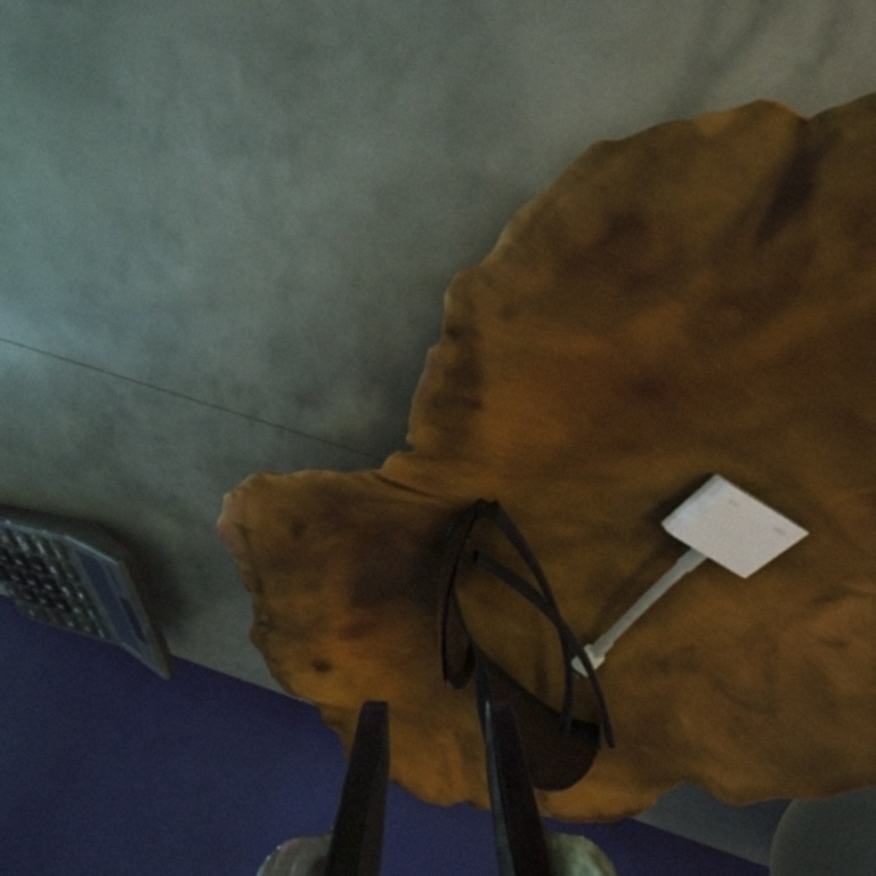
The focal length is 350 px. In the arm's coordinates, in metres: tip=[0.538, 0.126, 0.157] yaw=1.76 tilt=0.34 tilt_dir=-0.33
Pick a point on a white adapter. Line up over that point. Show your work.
White adapter: pixel (740, 520)
Where the gripper would land: (463, 557)
Error right in the image ≈ 0.096 m
Error up in the image ≈ 0.036 m
Image right, in the arm's axes = (cos(yaw), sin(yaw)) = (cos(1.76), sin(1.76)) = (-0.188, 0.982)
Image up, in the arm's axes = (-sin(yaw), cos(yaw)) = (-0.982, -0.188)
Move = error right × image right + error up × image up = 0.096 × (-0.188, 0.982) + 0.036 × (-0.982, -0.188) = (-0.053, 0.088) m
Goal = tip + move = (0.538, 0.126) + (-0.053, 0.088) = (0.485, 0.214) m
Distance to move = √((-0.053)² + 0.088²) = 0.103 m
Lined up before moving (within 0.02 m)? 0.103 ≥ 0.02, so no
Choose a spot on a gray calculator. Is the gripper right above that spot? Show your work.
Gray calculator: pixel (69, 595)
Where the gripper would land: (463, 557)
Error right in the image ≈ -0.252 m
Error up in the image ≈ -0.072 m
Image right, in the arm's axes = (cos(yaw), sin(yaw)) = (cos(1.76), sin(1.76)) = (-0.188, 0.982)
Image up, in the arm's axes = (-sin(yaw), cos(yaw)) = (-0.982, -0.188)
Move = error right × image right + error up × image up = -0.252 × (-0.188, 0.982) + (-0.072) × (-0.982, -0.188) = (0.118, -0.234) m
Goal = tip + move = (0.538, 0.126) + (0.118, -0.234) = (0.656, -0.108) m
Distance to move = √(0.118² + (-0.234)²) = 0.262 m
Lined up (within 0.02 m)? 0.262 ≥ 0.02, so no
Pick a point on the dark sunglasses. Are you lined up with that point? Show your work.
Dark sunglasses: pixel (544, 740)
Where the gripper would land: (463, 557)
Error right in the image ≈ 0.042 m
Error up in the image ≈ -0.078 m
Image right, in the arm's axes = (cos(yaw), sin(yaw)) = (cos(1.76), sin(1.76)) = (-0.188, 0.982)
Image up, in the arm's axes = (-sin(yaw), cos(yaw)) = (-0.982, -0.188)
Move = error right × image right + error up × image up = 0.042 × (-0.188, 0.982) + (-0.078) × (-0.982, -0.188) = (0.069, 0.056) m
Goal = tip + move = (0.538, 0.126) + (0.069, 0.056) = (0.607, 0.182) m
Distance to move = √(0.069² + 0.056²) = 0.089 m
Lined up (within 0.02 m)? 0.089 ≥ 0.02, so no
